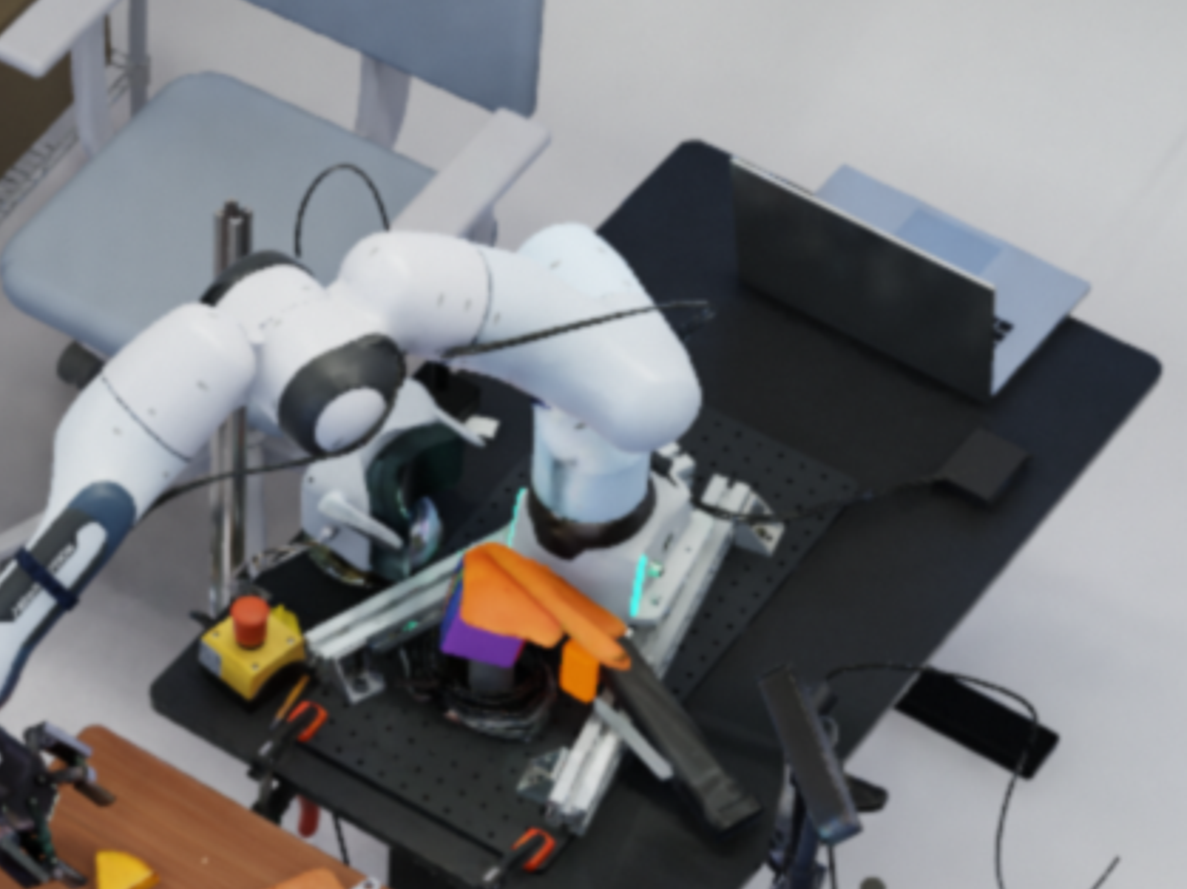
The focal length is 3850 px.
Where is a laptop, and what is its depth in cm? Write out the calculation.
Position in the image: (964, 330)
Edges: (732, 194), (1041, 344)
Apparent span = √((1041 − 732)² + (344 − 194)²) = 343 px
Physical span ≈ 37.2 cm
Distance from the camera = focal length × physical span / apparent span = 3850 × 37.2 / 343 = 417.6 cm
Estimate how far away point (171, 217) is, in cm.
449.1
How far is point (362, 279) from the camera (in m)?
3.343
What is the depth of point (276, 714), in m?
3.789
